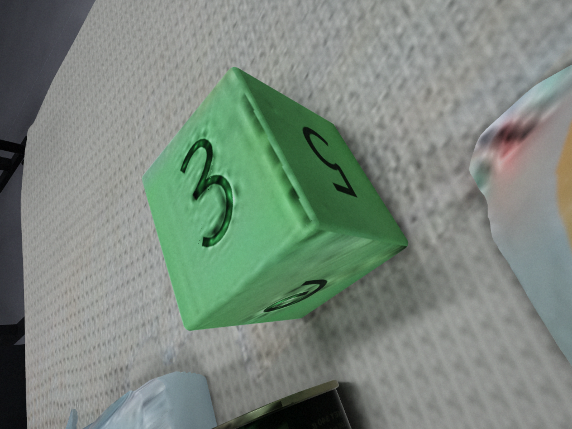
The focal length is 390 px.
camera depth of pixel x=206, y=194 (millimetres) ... 139
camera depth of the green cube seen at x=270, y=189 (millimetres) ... 120
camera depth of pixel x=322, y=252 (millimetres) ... 125
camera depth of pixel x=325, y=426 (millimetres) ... 143
